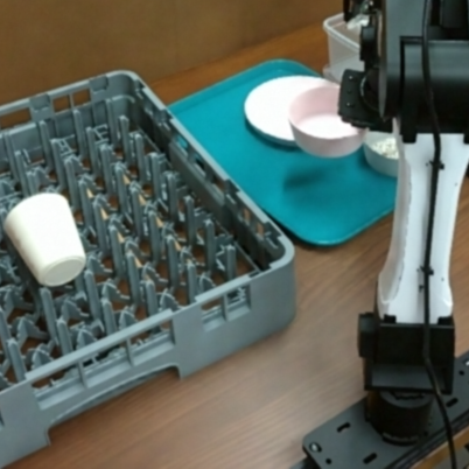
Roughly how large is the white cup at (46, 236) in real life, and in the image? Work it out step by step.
Actual size ≈ 10.3 cm
Endpoints: (28, 199), (68, 280)
Size in pixels = √((68 − 28)² + (280 − 199)²) = 90 px
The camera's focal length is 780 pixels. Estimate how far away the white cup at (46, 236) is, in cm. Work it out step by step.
Distance = focal length × actual size ÷ size in pixels = 780 × 10.3 ÷ 90 = 89.3 cm
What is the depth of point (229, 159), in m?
1.20
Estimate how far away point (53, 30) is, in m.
1.23
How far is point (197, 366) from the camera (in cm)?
88.8
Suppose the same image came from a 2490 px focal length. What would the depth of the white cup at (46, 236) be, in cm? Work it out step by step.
Distance = focal length × actual size ÷ size in pixels = 2490 × 10.3 ÷ 90 = 285.0 cm
